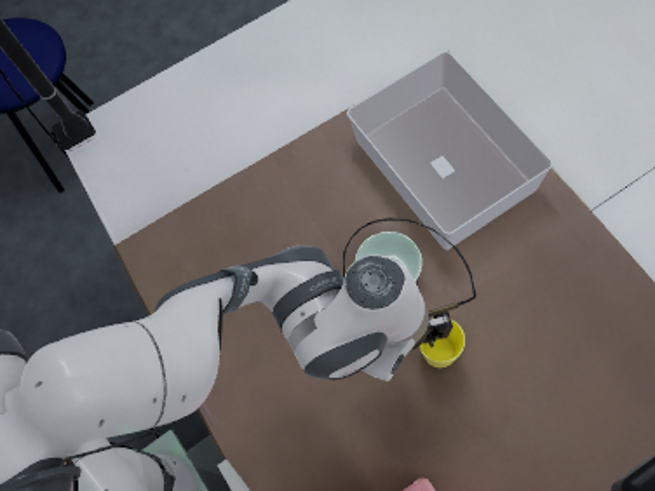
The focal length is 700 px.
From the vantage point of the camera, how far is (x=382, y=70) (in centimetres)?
148.0

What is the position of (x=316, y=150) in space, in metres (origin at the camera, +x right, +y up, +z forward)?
(-0.022, 0.191, 1.417)

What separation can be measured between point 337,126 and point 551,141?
428 mm

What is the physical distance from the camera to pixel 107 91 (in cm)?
248.1

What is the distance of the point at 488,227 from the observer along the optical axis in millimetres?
1310

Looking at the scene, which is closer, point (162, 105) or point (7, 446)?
point (7, 446)

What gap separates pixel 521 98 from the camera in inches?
55.73

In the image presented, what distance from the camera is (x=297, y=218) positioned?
4.467 feet

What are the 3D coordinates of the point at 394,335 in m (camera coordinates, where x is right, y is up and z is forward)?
(0.088, -0.116, 0.913)

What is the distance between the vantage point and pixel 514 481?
1.130m

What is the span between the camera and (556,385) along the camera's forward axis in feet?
3.877

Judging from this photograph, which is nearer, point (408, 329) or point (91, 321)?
point (408, 329)

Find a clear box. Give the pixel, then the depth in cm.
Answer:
(436,159), 137.5 cm

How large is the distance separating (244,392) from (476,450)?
407mm

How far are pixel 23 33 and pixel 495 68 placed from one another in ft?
4.428

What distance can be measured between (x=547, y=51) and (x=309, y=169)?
562 mm

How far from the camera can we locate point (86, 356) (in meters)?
0.663

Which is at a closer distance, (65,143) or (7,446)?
(7,446)
